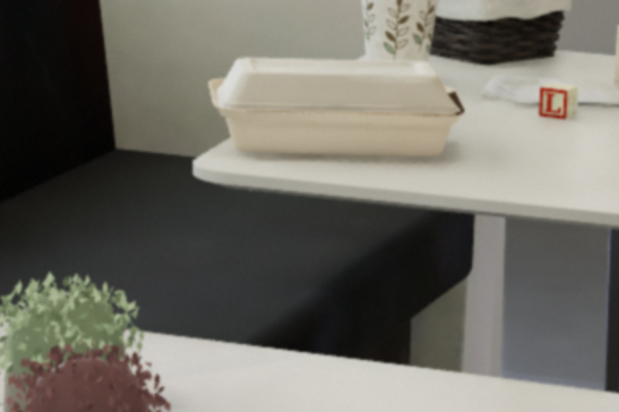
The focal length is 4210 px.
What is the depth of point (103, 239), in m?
4.703
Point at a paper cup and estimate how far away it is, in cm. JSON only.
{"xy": [390, 13], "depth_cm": 432.9}
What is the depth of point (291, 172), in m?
3.929
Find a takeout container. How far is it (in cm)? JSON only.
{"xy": [349, 101], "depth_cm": 398.5}
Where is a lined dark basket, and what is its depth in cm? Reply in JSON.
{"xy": [480, 38], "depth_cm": 447.6}
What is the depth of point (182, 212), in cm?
484.4
